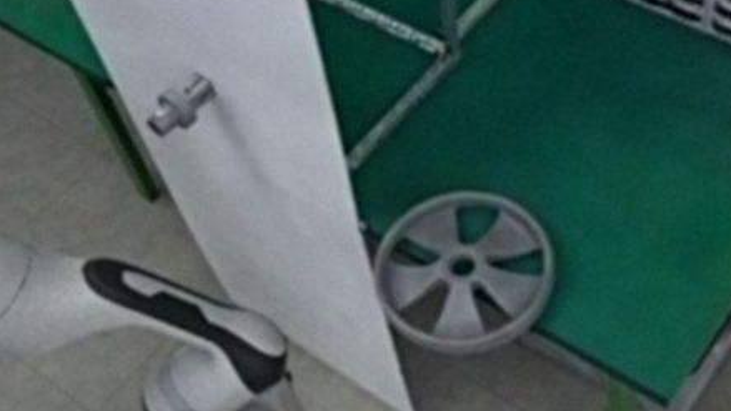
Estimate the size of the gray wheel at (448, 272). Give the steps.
Actual span ≈ 29.4 cm
Opposite edges: (372, 272), (554, 272)
Span in pixels = 554 − 372 = 182 px
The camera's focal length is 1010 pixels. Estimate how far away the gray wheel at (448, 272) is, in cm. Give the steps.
Depth = focal length × actual span / span in pixels = 1010 × 29.4 / 182 = 163.2 cm
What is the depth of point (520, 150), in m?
1.807
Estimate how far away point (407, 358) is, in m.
2.554
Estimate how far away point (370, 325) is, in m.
2.102
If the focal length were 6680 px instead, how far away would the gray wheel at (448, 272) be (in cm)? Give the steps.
Depth = focal length × actual span / span in pixels = 6680 × 29.4 / 182 = 1079.1 cm
